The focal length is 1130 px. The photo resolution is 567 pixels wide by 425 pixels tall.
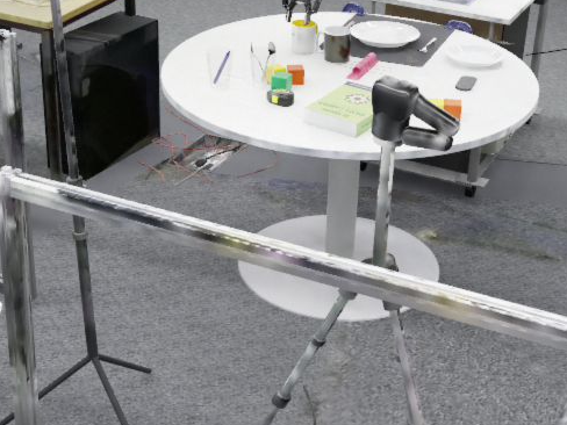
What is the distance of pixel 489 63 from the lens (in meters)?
3.64

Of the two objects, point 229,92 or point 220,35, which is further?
point 220,35

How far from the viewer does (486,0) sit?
4216 millimetres

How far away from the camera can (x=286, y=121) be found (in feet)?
10.63

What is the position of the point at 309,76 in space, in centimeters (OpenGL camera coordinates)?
(8.3, 43.1, -355.6)

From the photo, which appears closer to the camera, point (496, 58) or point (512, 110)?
point (512, 110)

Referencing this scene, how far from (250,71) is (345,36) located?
0.33 metres

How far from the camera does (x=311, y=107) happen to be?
321.6cm

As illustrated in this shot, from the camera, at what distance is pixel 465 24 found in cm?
396.4

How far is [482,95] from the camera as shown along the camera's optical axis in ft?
11.32

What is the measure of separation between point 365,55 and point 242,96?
21.55 inches

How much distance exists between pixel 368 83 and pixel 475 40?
1.898 feet

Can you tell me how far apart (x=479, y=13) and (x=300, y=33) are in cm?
77.5

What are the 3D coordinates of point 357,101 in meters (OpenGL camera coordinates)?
(0.214, 0.322, -3.269)

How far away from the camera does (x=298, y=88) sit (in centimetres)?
346.0

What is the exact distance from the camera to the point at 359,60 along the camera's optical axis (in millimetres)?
3686

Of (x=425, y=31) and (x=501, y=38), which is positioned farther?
(x=501, y=38)

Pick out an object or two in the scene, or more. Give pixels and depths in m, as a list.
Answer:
- dark mug [335,50]: 3.625 m
- green book [345,102]: 3.258 m
- small white plate [482,55]: 3.750 m
- clear glass [266,70]: 3.397 m
- white mug [299,47]: 3.705 m
- large white plate [377,34]: 3.877 m
